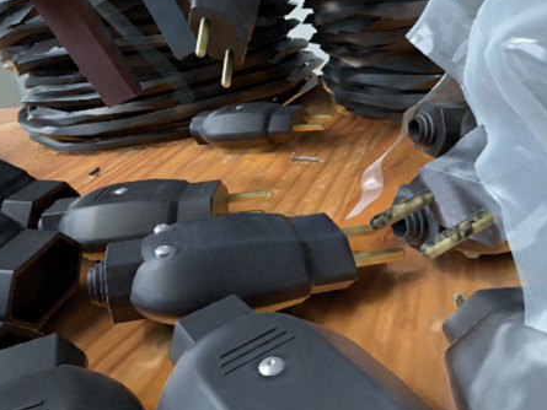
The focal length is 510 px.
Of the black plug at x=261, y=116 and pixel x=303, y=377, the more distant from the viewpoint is the black plug at x=261, y=116.
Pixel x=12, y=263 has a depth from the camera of 0.154m.
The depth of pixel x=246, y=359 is 0.097m.
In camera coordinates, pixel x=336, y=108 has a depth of 0.373m.
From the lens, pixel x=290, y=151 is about 0.294m away.
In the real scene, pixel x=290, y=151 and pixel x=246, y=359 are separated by 0.206m, point to point.
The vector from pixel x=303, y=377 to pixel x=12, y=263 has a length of 0.105m.
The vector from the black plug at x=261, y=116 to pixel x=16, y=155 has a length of 0.219m.
